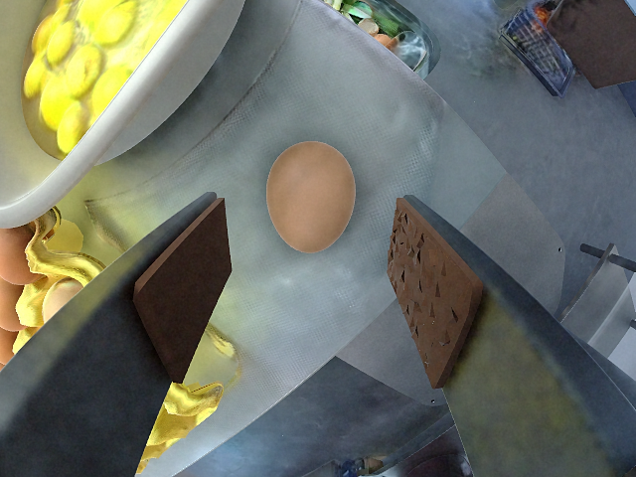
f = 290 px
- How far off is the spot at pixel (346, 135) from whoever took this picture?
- 5.9 inches.
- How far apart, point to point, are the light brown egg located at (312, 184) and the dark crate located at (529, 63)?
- 48.0 inches.
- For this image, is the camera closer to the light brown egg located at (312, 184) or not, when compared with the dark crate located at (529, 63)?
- Yes.
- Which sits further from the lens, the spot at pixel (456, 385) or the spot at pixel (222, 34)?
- The spot at pixel (222, 34).
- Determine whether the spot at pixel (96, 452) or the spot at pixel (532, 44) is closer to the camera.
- The spot at pixel (96, 452).
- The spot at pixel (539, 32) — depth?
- 28.3 inches.
